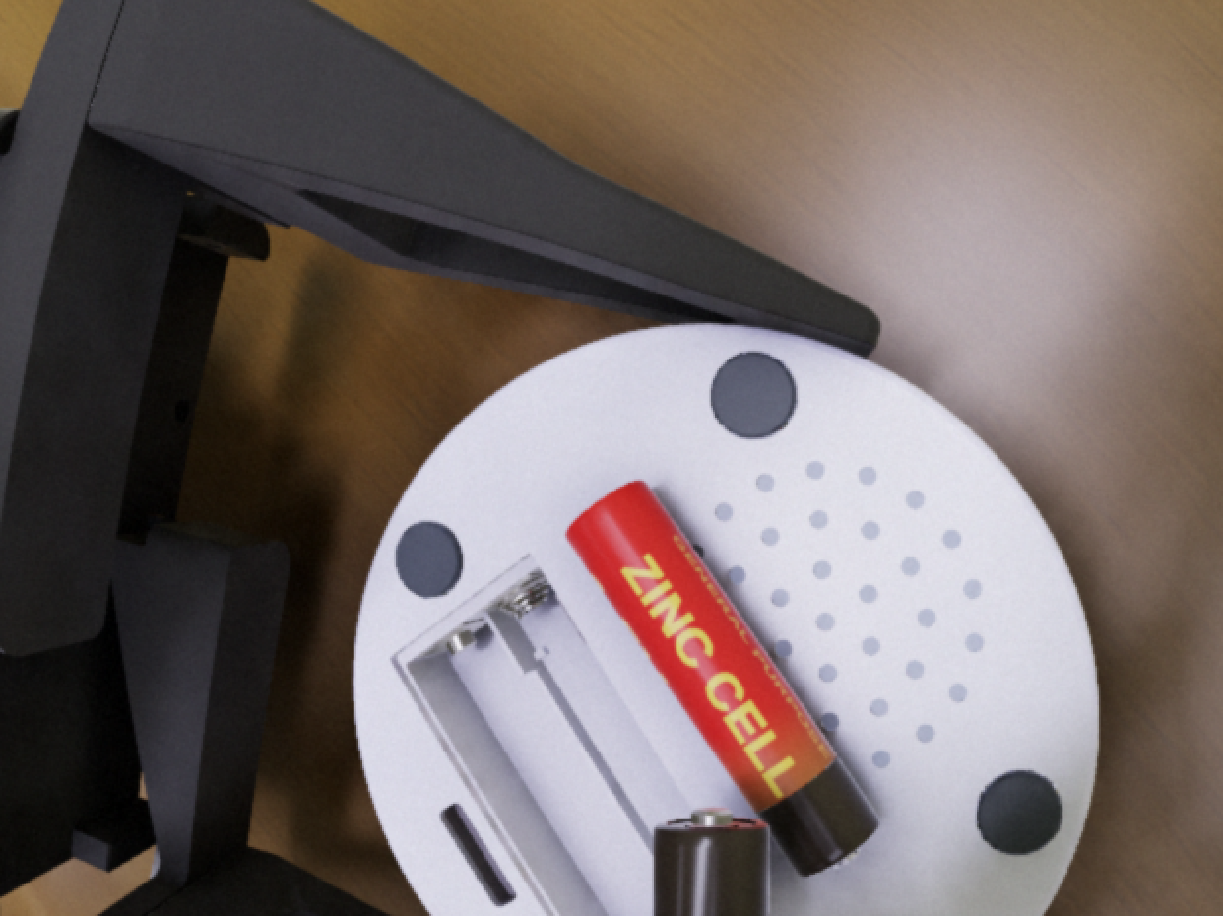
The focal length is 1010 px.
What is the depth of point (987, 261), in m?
0.13
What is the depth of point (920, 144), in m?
0.13
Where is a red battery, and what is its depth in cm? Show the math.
Pixel: (666, 588)
Endpoints: (599, 498), (848, 860)
Apparent size = √((848 − 599)² + (860 − 498)²) = 439 px
Real size ≈ 4.3 cm
Distance from the camera = focal length × real size ÷ apparent size = 1010 × 4.3 ÷ 439 = 9.9 cm
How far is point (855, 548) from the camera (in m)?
0.10
